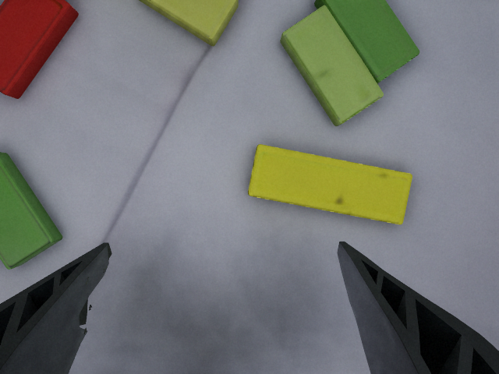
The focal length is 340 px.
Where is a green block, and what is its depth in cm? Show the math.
Pixel: (386, 44)
Endpoints: (350, 41), (390, 8)
Size in pixels = √((390 - 350)² + (41 - 8)²) = 52 px
Physical size ≈ 2.9 cm
Distance from the camera = focal length · physical size / size in pixels = 340 · 2.9 / 52 = 19.0 cm
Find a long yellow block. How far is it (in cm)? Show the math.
Pixel: (385, 194)
Endpoints: (251, 169), (407, 199)
Size in pixels = √((407 - 251)² + (199 - 169)²) = 159 px
Physical size ≈ 9.1 cm
Distance from the camera = focal length · physical size / size in pixels = 340 · 9.1 / 159 = 19.5 cm
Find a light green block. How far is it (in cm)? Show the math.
Pixel: (337, 92)
Endpoints: (301, 20), (360, 111)
Size in pixels = √((360 - 301)² + (111 - 20)²) = 108 px
Physical size ≈ 6.1 cm
Distance from the camera = focal length · physical size / size in pixels = 340 · 6.1 / 108 = 19.2 cm
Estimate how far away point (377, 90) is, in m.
0.19
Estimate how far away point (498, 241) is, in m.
0.21
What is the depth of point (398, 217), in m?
0.20
